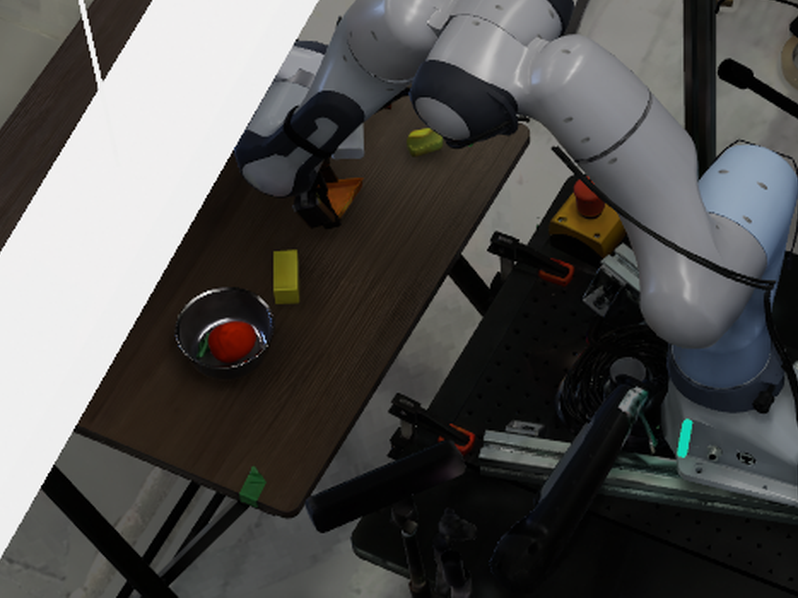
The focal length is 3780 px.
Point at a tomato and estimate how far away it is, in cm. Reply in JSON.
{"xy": [228, 349], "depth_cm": 450.8}
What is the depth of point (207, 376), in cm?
451.4
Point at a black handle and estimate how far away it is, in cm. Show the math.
Pixel: (585, 479)
Opposite edges: (509, 590), (663, 374)
Apparent size = √((663 - 509)² + (590 - 374)²) = 265 px
True size ≈ 31.1 cm
Distance from the camera = focal length · true size / apparent size = 3780 · 31.1 / 265 = 443.6 cm
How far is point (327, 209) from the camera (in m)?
4.55
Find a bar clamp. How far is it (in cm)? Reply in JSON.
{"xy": [537, 260], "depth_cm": 455.2}
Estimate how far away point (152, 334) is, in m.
4.57
